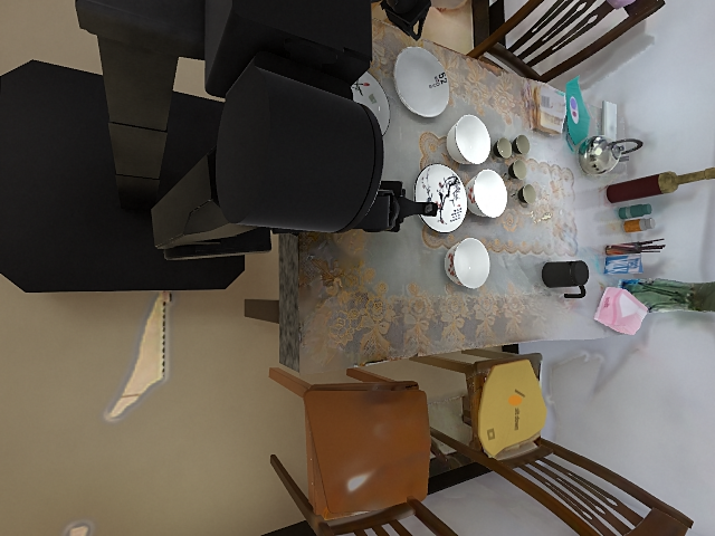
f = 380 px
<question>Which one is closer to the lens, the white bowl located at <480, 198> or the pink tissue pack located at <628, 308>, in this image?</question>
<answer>white bowl</answer>
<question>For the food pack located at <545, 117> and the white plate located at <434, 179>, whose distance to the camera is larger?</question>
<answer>food pack</answer>
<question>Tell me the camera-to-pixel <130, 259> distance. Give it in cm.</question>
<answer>106.9</answer>
